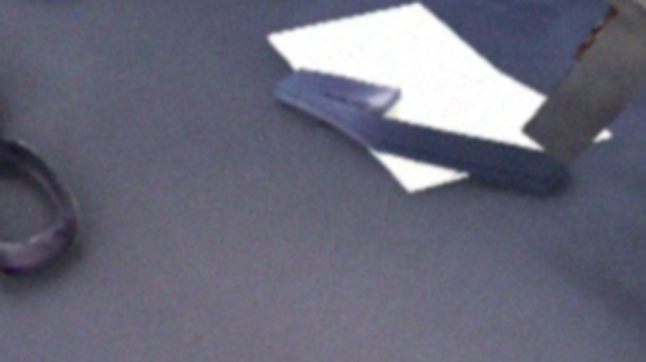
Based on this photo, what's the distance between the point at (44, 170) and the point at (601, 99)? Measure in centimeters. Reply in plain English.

In the real scene, the point at (44, 170) and the point at (601, 99) are separated by 22.2 centimeters, point to point.

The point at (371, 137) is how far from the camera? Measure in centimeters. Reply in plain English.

The distance between the lens and the point at (371, 137) is 34.1 centimeters.

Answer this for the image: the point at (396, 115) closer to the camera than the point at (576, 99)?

No.

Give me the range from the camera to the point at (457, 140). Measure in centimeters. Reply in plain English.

The distance between the lens and the point at (457, 140) is 33.7 centimeters.

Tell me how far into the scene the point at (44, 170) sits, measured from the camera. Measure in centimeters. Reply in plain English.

From the lens, the point at (44, 170) is about 32.3 centimeters away.

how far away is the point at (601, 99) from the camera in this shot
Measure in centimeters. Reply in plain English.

The camera sees the point at (601, 99) at a depth of 24.6 centimeters.

